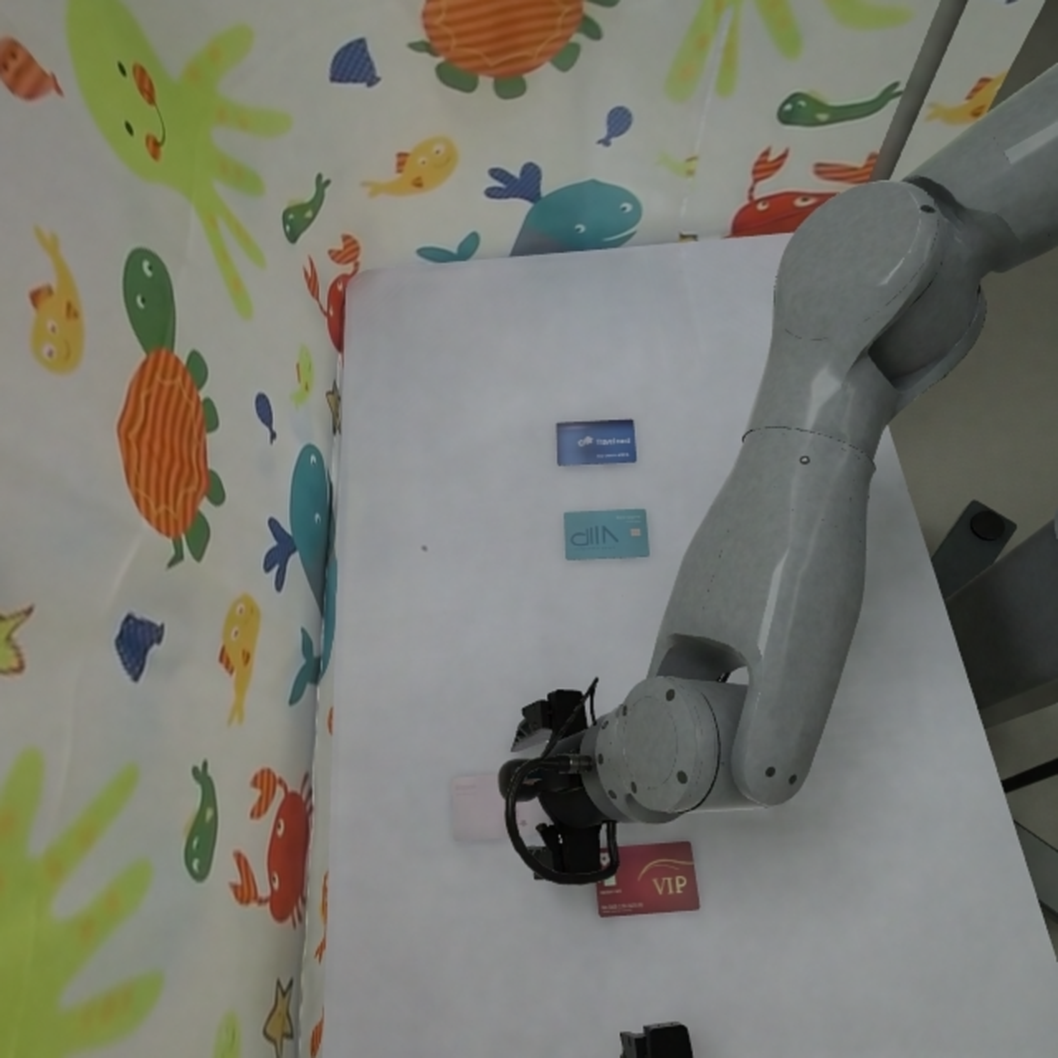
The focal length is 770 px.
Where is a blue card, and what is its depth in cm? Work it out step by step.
Position in the image: (600, 447)
Endpoints: (557, 444), (634, 440)
Apparent span = √((634 − 557)² + (444 − 440)²) = 77 px
Real span ≈ 8.4 cm
Distance = focal length × real span / apparent span = 770 × 8.4 / 77 = 84.0 cm
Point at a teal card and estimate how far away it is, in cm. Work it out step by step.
Position in the image: (586, 531)
Endpoints: (565, 536), (648, 532)
Apparent span = √((648 − 565)² + (536 − 532)²) = 83 px
Real span ≈ 8.5 cm
Distance = focal length × real span / apparent span = 770 × 8.5 / 83 = 78.9 cm
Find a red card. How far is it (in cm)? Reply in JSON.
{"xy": [645, 868], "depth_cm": 66.1}
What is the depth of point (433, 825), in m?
0.69
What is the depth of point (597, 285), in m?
0.93
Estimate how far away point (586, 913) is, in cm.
65.2
